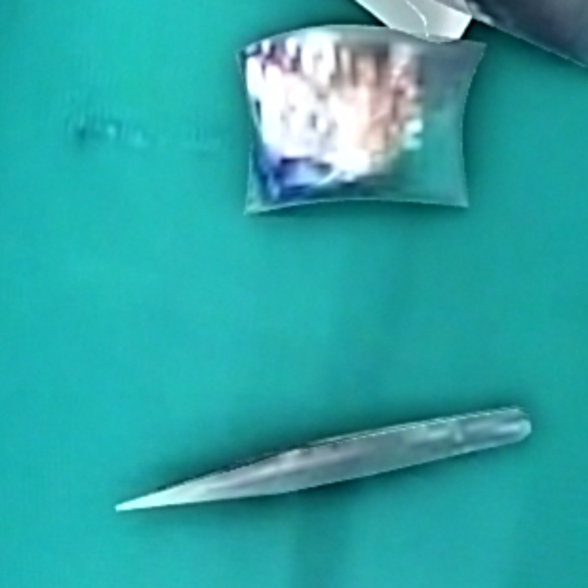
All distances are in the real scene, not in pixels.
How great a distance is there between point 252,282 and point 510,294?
0.199ft

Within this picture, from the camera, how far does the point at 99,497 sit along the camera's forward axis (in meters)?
0.226

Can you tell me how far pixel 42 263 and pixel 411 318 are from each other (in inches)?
3.45

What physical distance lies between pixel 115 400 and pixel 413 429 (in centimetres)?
7.3

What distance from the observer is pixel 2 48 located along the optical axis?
22.3 cm

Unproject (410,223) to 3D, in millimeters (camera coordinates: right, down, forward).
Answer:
(27, -16, 205)

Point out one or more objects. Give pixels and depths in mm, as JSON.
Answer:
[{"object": "tweezers", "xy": [404, 450], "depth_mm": 203}]

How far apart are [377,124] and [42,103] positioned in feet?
0.257

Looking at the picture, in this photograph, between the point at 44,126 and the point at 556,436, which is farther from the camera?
the point at 44,126

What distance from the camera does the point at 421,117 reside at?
194 millimetres

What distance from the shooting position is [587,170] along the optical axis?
196mm

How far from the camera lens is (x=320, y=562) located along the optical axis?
21.5 cm

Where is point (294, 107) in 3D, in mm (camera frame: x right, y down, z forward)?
(1, -39, 199)

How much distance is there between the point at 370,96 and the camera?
0.195 meters

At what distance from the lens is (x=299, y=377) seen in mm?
213

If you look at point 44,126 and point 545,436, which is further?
point 44,126

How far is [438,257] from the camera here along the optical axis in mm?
204
